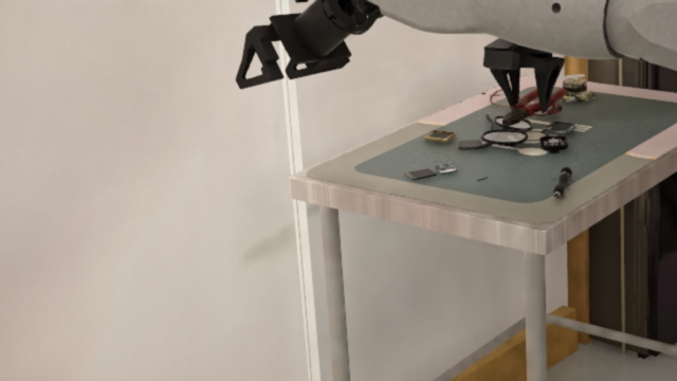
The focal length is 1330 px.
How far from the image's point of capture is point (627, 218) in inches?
100.95

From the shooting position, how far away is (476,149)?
6.380 ft

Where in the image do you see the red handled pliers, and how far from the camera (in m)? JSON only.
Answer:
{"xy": [522, 109], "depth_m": 1.903}

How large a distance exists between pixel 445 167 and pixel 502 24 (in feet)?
1.68

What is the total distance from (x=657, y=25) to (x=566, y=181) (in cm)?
53.2

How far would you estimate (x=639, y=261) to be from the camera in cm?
257.3

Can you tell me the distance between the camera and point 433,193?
177.9cm

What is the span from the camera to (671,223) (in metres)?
2.56

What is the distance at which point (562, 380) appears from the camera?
2576 mm

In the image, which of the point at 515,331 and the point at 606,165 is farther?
the point at 515,331

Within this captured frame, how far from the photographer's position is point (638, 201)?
253.6 cm

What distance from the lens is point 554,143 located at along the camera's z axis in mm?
1922

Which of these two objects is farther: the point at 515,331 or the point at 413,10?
the point at 515,331

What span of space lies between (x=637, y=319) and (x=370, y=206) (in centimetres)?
100.9

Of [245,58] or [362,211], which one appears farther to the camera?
[362,211]

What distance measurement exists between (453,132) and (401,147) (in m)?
0.09

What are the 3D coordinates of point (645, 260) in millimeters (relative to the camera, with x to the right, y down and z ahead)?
(594, 136, 2564)

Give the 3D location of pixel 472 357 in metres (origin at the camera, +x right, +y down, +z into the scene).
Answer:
(0.230, 0.287, 2.283)
